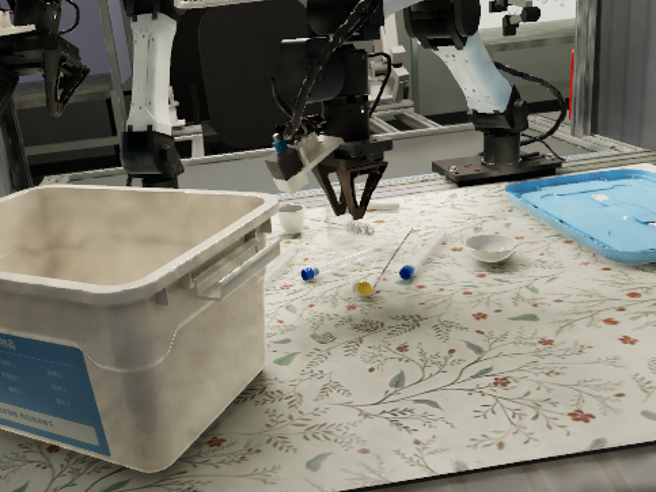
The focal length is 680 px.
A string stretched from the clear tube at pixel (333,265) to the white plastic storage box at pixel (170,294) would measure 0.415 m.
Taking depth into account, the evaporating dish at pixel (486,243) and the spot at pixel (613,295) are 0.185 m apart.
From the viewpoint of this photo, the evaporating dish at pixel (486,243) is 0.920 m away.
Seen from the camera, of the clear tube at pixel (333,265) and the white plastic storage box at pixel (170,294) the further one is the clear tube.
